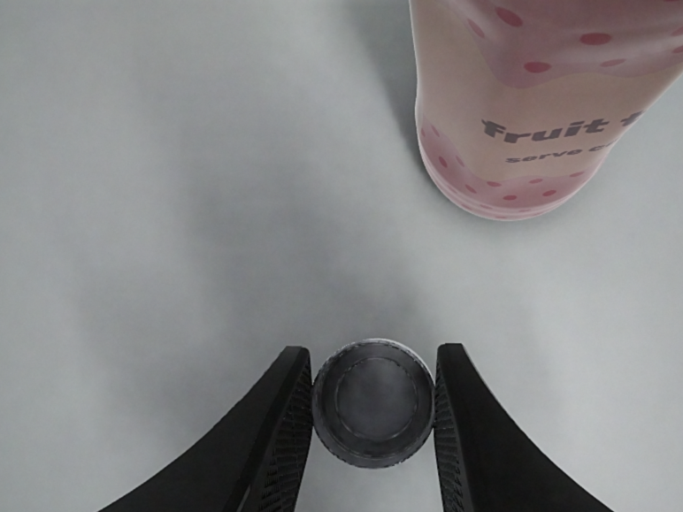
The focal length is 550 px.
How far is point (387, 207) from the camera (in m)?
0.212
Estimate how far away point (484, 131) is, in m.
0.122
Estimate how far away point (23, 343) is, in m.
0.217
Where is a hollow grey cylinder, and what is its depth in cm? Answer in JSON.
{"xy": [349, 394], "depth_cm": 14.0}
